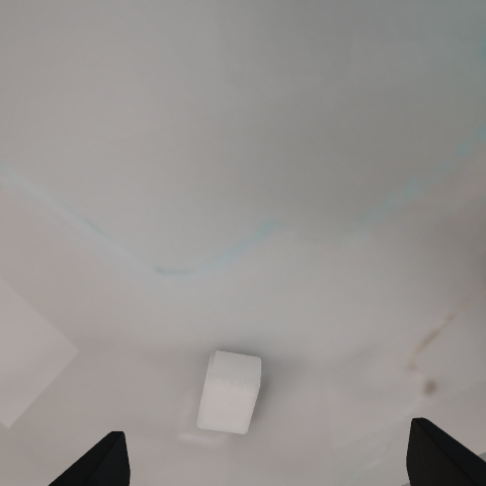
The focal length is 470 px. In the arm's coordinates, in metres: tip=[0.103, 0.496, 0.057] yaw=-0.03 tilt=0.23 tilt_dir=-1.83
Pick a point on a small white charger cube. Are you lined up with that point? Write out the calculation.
Small white charger cube: at (241, 386)
Spot straight below the gripper: (276, 168)
Offset right in the picture ≈ -0.019 m
Offset up in the picture ≈ -0.133 m
Picture right, in the arm's axes = (cos(yaw), sin(yaw)) = (cos(-0.03), sin(-0.03)) = (1.000, -0.030)
Picture up, in the arm's axes = (-sin(yaw), cos(yaw)) = (0.030, 1.000)
Move = offset right · picture right + offset up · picture up = -0.019 · (1.000, -0.030) + (-0.133) · (0.030, 1.000) = (-0.023, -0.132) m
Goal = tip + move = (0.103, 0.496) + (-0.023, -0.132) = (0.080, 0.364) m
Distance to move = √((-0.023)² + (-0.132)²) = 0.134 m
Lined up (within 0.02 m)? 0.134 ≥ 0.02, so no
